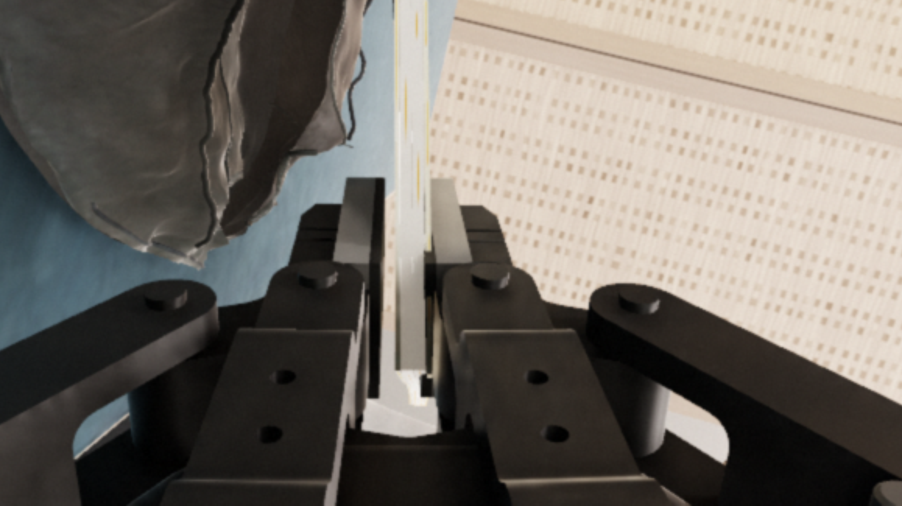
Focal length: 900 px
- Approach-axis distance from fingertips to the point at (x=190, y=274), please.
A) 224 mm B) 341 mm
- A) 224 mm
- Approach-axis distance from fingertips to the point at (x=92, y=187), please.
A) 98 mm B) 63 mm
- A) 98 mm
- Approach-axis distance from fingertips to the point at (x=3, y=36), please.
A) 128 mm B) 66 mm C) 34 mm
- B) 66 mm
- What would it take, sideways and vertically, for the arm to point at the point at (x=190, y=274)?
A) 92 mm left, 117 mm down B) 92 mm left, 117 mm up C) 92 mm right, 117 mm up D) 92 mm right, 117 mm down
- A) 92 mm left, 117 mm down
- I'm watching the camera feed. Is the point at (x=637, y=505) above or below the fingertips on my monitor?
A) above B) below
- B) below
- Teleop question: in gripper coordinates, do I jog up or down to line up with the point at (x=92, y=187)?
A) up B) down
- B) down
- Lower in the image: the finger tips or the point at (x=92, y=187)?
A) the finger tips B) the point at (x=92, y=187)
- A) the finger tips
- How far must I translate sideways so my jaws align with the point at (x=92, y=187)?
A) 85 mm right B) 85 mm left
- B) 85 mm left
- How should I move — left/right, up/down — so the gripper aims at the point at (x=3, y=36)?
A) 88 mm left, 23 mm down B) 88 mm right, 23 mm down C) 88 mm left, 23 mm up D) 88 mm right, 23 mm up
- C) 88 mm left, 23 mm up
